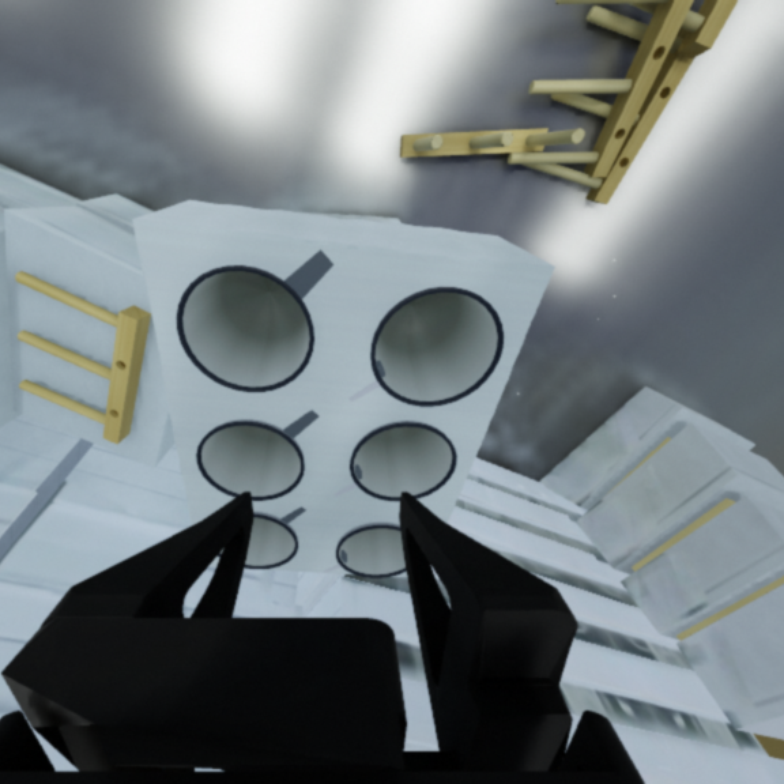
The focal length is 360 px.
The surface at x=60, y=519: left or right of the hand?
left
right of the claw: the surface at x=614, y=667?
yes
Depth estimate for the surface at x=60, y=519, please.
about 0.384 m
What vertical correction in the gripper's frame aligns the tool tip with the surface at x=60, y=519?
down by 0.171 m
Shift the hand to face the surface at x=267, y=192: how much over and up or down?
left by 0.071 m, then up by 0.154 m
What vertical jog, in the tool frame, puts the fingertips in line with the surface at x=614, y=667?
down by 0.296 m
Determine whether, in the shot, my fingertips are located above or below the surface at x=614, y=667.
above
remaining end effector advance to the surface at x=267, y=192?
about 0.305 m
